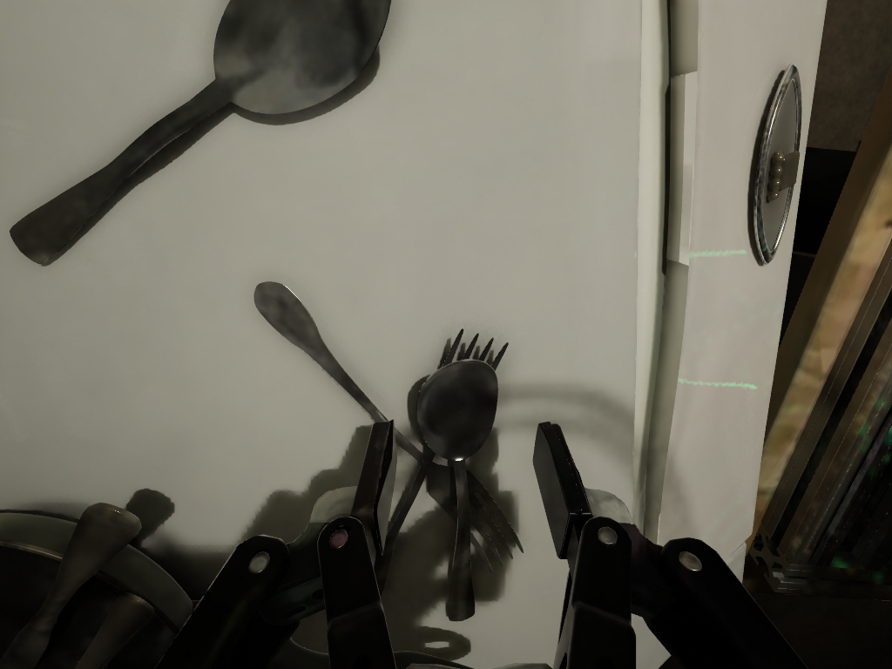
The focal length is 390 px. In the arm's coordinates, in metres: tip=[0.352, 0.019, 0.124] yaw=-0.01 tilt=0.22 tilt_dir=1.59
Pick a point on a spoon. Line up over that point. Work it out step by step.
Spoon: pixel (452, 391)
Where the gripper would land: (463, 391)
Offset right in the image: about -0.005 m
Offset up in the image: about 0.001 m
Image right, in the arm's axes = (cos(yaw), sin(yaw)) = (cos(-0.01), sin(-0.01)) = (1.000, -0.010)
Image up, in the arm's axes = (-sin(yaw), cos(yaw)) = (0.010, 1.000)
Move = offset right * image right + offset up * image up = -0.005 * (1.000, -0.010) + 0.001 * (0.010, 1.000) = (-0.005, 0.001) m
Target = tip + move = (0.352, 0.019) + (-0.005, 0.001) = (0.347, 0.020) m
Length of the move = sqrt((-0.005)^2 + 0.001^2) = 0.005 m
Lined up before moving (within 0.02 m)? 0.005 < 0.02, so yes
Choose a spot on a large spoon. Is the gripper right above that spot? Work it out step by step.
Large spoon: pixel (282, 64)
Where the gripper would land: (463, 391)
Offset right in the image: about -0.064 m
Offset up in the image: about 0.126 m
Image right, in the arm's axes = (cos(yaw), sin(yaw)) = (cos(-0.01), sin(-0.01)) = (1.000, -0.010)
Image up, in the arm's axes = (-sin(yaw), cos(yaw)) = (0.010, 1.000)
Move = offset right * image right + offset up * image up = -0.064 * (1.000, -0.010) + 0.126 * (0.010, 1.000) = (-0.063, 0.127) m
Target = tip + move = (0.352, 0.019) + (-0.063, 0.127) = (0.289, 0.146) m
Length of the move = sqrt((-0.063)^2 + 0.127^2) = 0.142 m
Lined up (within 0.02 m)? 0.142 >= 0.02, so no
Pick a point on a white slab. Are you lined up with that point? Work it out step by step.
White slab: pixel (718, 292)
Where the gripper would land: (463, 391)
Offset right in the image: about 0.135 m
Offset up in the image: about 0.035 m
Image right, in the arm's axes = (cos(yaw), sin(yaw)) = (cos(-0.01), sin(-0.01)) = (1.000, -0.010)
Image up, in the arm's axes = (-sin(yaw), cos(yaw)) = (0.010, 1.000)
Move = offset right * image right + offset up * image up = 0.135 * (1.000, -0.010) + 0.035 * (0.010, 1.000) = (0.135, 0.034) m
Target = tip + move = (0.352, 0.019) + (0.135, 0.034) = (0.487, 0.053) m
Length of the move = sqrt(0.135^2 + 0.034^2) = 0.139 m
Lined up (within 0.02 m)? 0.139 >= 0.02, so no
